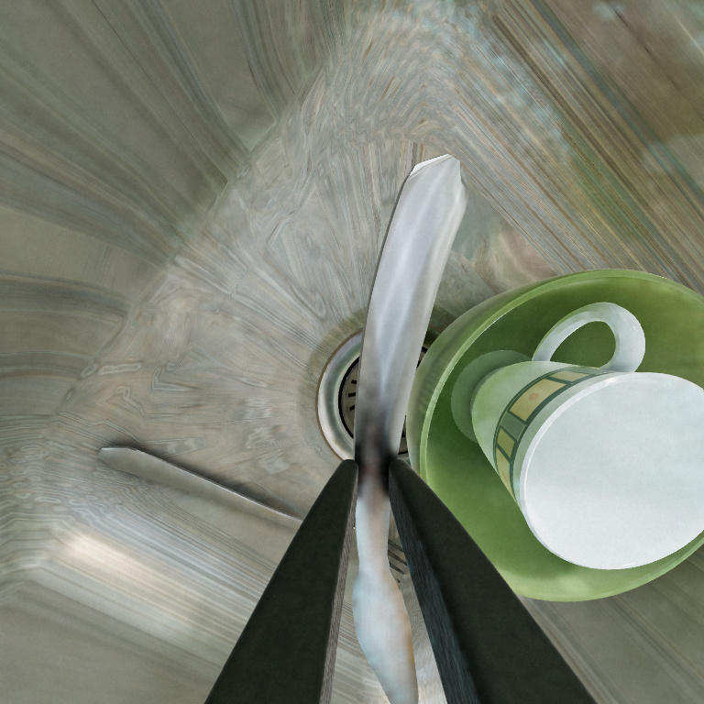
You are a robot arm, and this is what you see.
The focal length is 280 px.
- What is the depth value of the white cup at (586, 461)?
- 16.1 cm
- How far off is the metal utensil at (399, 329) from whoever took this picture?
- 7.4 cm
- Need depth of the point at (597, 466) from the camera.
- 15.5 cm
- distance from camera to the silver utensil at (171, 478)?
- 17.3 cm
